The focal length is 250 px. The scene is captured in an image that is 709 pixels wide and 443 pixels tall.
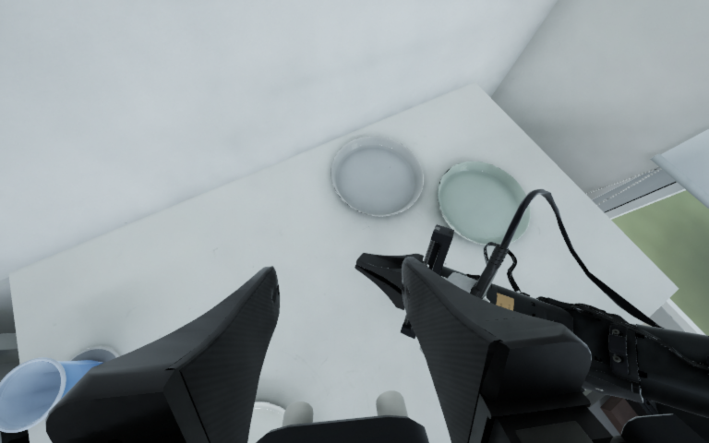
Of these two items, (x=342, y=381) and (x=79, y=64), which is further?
(x=342, y=381)

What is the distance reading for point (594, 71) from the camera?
552 mm

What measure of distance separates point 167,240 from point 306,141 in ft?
1.007

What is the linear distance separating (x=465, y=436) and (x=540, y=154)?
67.9cm

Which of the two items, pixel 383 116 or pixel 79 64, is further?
pixel 383 116

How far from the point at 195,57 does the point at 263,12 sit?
0.094 m

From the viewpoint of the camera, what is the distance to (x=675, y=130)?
49.1 centimetres

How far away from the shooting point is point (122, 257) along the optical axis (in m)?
0.423

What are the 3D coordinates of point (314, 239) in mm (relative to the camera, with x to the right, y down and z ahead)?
(-73, 33, 461)

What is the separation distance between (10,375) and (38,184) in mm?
224

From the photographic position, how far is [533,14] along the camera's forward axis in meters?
0.548

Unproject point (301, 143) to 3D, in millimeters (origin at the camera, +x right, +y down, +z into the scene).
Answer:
(-107, -157, 508)

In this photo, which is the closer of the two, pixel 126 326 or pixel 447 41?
pixel 126 326

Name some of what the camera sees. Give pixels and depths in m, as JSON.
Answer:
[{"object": "grey oval dish", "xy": [390, 175], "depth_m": 0.520}]

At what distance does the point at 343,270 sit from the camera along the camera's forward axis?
44.3 cm

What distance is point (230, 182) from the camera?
0.491 meters

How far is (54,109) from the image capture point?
263mm

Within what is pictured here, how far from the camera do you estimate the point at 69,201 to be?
356mm
